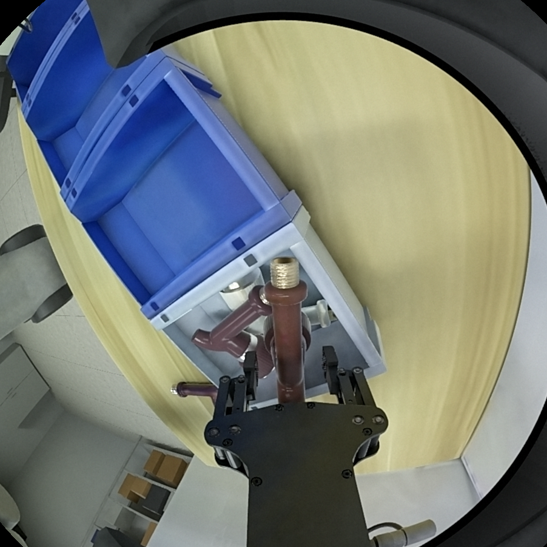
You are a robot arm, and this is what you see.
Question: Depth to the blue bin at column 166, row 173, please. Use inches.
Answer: 8.2

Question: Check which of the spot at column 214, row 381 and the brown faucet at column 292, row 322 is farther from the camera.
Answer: spot at column 214, row 381

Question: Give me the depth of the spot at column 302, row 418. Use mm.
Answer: 110

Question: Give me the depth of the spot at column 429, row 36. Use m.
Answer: 0.009

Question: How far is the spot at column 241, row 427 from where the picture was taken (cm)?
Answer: 10.6

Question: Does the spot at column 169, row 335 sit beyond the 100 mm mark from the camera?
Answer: yes

